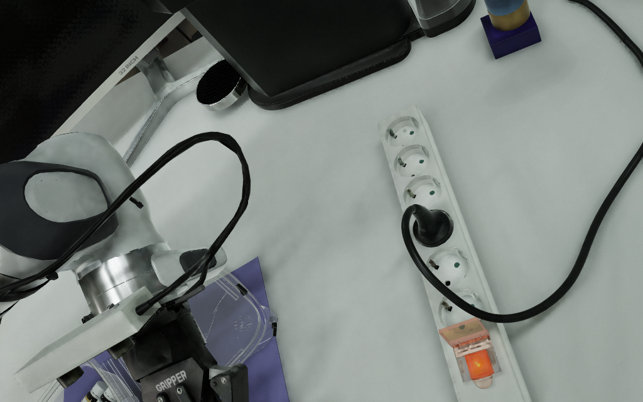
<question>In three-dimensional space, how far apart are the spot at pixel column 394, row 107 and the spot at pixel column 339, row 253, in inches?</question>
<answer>7.7</answer>
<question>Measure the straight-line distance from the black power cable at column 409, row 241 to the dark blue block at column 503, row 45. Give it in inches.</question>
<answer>11.5</answer>
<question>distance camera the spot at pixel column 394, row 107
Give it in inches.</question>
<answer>25.1</answer>
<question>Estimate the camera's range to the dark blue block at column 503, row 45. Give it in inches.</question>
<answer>22.7</answer>
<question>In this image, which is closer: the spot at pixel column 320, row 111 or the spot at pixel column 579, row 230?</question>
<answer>spot at pixel column 579, row 230</answer>
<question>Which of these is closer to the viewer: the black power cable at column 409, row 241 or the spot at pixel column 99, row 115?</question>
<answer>black power cable at column 409, row 241</answer>
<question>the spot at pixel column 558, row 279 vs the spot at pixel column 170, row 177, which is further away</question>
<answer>spot at pixel column 170, row 177</answer>
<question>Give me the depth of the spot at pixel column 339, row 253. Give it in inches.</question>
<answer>22.8</answer>
